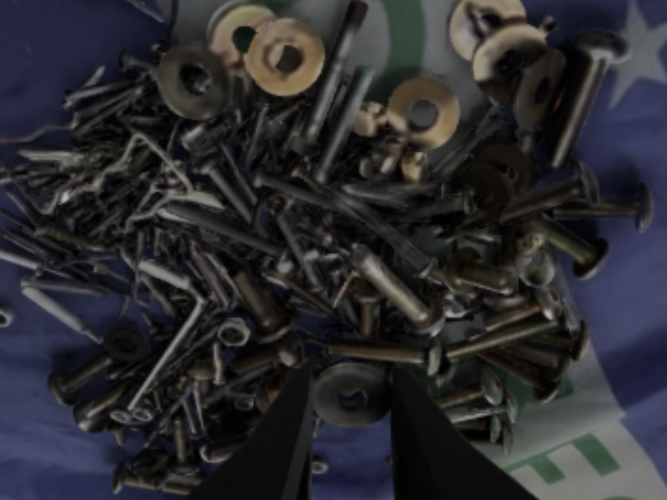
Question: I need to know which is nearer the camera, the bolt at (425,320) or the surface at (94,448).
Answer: bolt at (425,320)

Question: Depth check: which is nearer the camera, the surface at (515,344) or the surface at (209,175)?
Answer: surface at (209,175)

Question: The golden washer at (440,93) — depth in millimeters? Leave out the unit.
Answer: 148

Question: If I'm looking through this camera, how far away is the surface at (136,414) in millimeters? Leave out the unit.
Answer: 216

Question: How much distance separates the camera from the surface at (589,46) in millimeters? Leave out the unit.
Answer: 135

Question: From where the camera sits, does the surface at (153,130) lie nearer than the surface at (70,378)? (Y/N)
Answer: Y.

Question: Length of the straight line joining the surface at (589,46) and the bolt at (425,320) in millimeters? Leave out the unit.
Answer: 79

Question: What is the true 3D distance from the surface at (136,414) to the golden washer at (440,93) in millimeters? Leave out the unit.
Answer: 143

